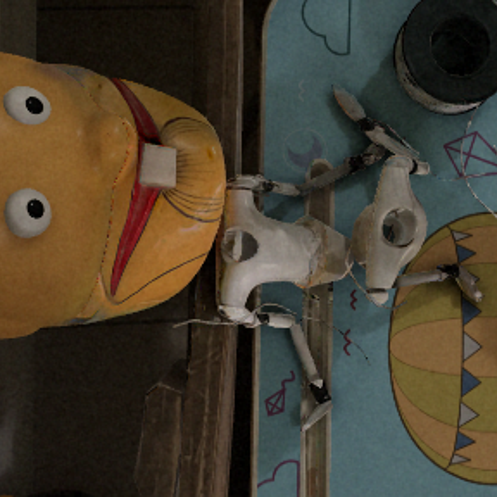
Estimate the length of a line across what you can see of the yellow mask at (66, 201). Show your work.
Actual size ≈ 15.7 cm
Endpoints: (66, 64), (66, 326)
Size in the image = 326 - 64 = 262 px
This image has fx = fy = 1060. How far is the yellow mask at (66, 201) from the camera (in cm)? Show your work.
Depth = focal length · actual size / size in the image = 1060 · 15.7 / 262 = 63.5 cm
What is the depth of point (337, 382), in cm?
78.3
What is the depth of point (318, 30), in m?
0.802
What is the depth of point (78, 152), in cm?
59.3
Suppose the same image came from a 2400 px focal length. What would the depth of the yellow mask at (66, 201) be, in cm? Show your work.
Depth = focal length · actual size / size in the image = 2400 · 15.7 / 262 = 143.8 cm
